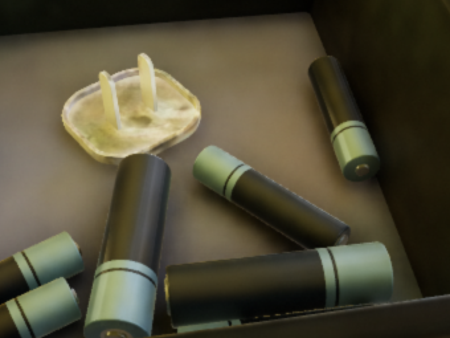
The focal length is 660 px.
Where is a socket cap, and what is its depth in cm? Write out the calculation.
Location: (118, 131)
Endpoints: (99, 74), (161, 151)
Span in the image = √((161 - 99)² + (151 - 74)²) = 99 px
True span ≈ 2.6 cm
Distance = focal length · true span / span in the image = 660 · 2.6 / 99 = 17.3 cm
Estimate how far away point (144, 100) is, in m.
0.19
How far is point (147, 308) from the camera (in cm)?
14.0
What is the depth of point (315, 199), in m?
0.17
